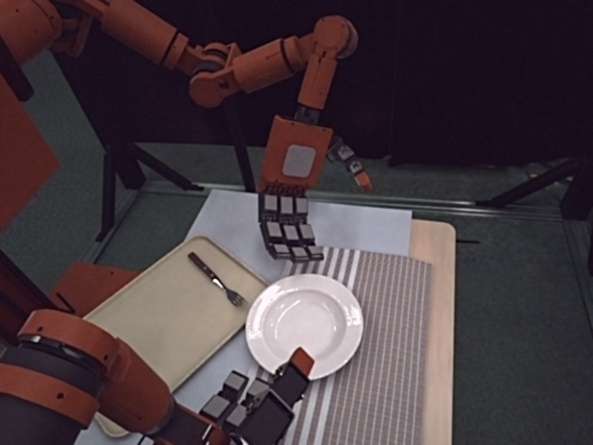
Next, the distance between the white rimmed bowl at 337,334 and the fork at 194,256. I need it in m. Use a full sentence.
The actual distance between the white rimmed bowl at 337,334 and the fork at 194,256 is close to 0.36 m.
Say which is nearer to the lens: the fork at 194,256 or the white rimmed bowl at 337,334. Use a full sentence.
Between the fork at 194,256 and the white rimmed bowl at 337,334, the one closer to the camera is the white rimmed bowl.
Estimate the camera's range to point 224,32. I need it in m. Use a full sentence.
Relative to the camera, point 224,32 sits at a depth of 1.84 m.
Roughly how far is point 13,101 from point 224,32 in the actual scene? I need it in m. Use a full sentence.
The distance separating point 13,101 and point 224,32 is roughly 1.30 m.
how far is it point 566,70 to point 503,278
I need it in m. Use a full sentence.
The direct distance between point 566,70 and point 503,278 works out to 0.84 m.
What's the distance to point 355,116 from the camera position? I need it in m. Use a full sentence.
From the viewpoint of this photo, point 355,116 is 1.97 m away.
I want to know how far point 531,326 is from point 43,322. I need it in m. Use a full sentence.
Measured point to point, point 531,326 and point 43,322 are 1.54 m apart.
